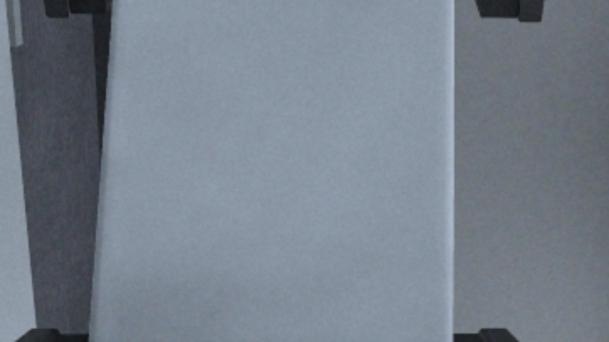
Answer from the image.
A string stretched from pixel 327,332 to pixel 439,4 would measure 5cm.
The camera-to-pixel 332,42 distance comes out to 16cm.
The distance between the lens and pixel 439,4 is 16cm.
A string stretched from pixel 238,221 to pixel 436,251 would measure 3cm.
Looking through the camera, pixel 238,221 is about 15cm away.
